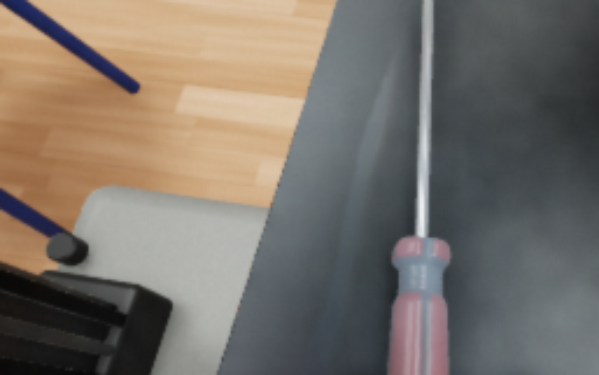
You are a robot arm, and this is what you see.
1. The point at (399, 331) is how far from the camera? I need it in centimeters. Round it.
11 centimeters
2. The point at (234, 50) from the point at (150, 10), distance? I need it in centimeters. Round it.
22 centimeters
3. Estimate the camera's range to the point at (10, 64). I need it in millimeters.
1309 millimeters
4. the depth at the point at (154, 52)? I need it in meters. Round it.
1.23 meters
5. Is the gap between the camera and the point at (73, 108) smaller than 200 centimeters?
yes
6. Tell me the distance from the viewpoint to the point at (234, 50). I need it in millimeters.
1181 millimeters
